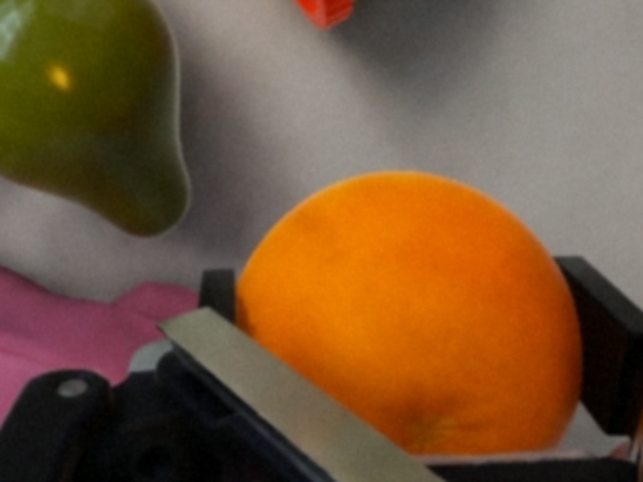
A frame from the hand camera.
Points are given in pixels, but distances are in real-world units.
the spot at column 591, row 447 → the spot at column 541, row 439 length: 20 centimeters
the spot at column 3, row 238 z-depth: 26 centimeters
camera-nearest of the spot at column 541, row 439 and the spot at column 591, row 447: the spot at column 541, row 439
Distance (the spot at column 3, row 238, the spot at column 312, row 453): 21 centimeters
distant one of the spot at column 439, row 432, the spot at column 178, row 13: the spot at column 178, row 13
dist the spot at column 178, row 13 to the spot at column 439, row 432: 16 centimeters
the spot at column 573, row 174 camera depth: 27 centimeters
